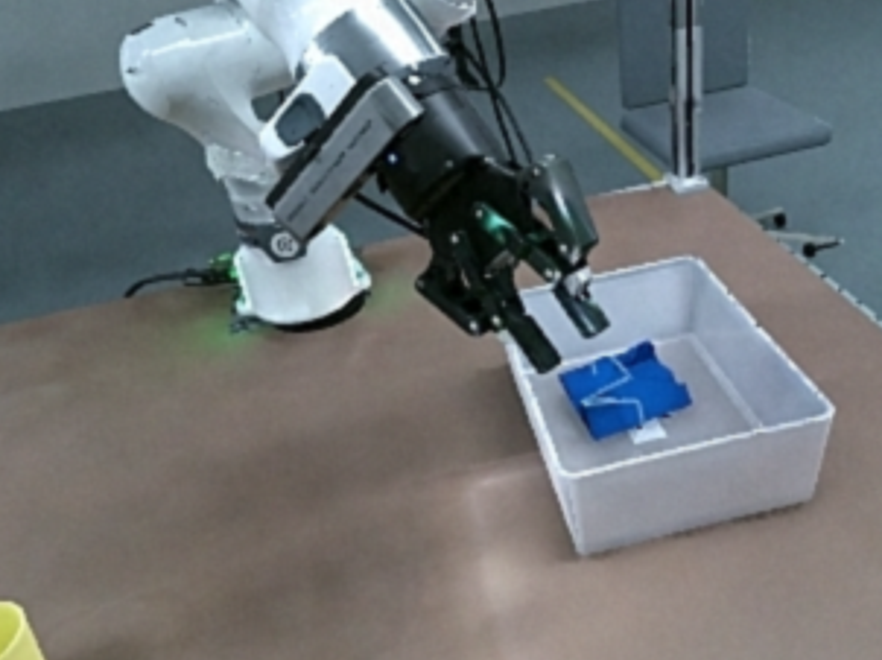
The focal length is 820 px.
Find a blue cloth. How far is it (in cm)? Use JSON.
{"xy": [649, 384], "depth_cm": 86.8}
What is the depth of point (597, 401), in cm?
84.7
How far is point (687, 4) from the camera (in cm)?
123.0
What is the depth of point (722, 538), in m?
0.727
